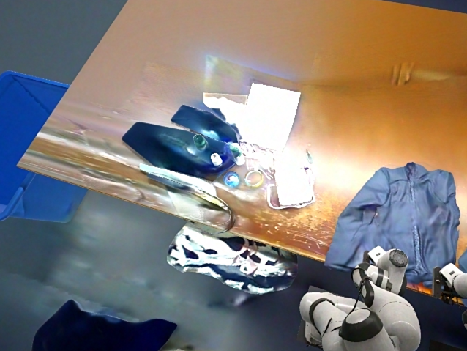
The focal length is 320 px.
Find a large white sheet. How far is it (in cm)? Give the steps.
Location: (262, 108)
Opposite edges: (245, 110), (292, 123)
Size in the image = √((292 - 245)² + (123 - 110)²) = 49 px
True size ≈ 30.2 cm
Distance = focal length × true size / size in the image = 320 × 30.2 / 49 = 197.2 cm
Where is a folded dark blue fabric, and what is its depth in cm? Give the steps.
Location: (205, 126)
Opposite edges: (203, 134), (212, 112)
Size in the image = √((212 - 203)² + (134 - 112)²) = 24 px
True size ≈ 14.0 cm
Distance = focal length × true size / size in the image = 320 × 14.0 / 24 = 186.7 cm
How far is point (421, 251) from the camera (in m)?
1.528
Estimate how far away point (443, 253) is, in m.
1.517
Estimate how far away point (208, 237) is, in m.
1.807
